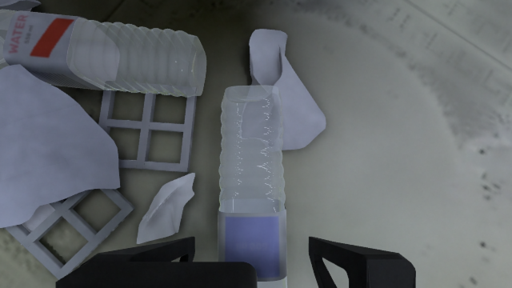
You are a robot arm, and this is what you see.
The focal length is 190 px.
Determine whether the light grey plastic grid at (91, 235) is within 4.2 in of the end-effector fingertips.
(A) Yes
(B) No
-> (B)
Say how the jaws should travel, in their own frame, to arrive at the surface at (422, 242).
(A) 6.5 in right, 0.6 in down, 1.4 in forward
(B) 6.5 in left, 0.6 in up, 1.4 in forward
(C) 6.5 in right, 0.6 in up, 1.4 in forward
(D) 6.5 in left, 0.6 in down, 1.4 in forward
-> (A)
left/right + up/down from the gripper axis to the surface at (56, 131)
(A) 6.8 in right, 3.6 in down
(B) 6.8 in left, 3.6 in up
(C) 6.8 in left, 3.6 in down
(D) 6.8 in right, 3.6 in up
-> (B)
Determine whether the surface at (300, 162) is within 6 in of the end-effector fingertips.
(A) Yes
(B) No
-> (A)
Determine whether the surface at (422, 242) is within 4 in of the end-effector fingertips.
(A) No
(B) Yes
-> (A)
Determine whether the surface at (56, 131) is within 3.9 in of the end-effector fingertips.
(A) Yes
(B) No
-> (B)
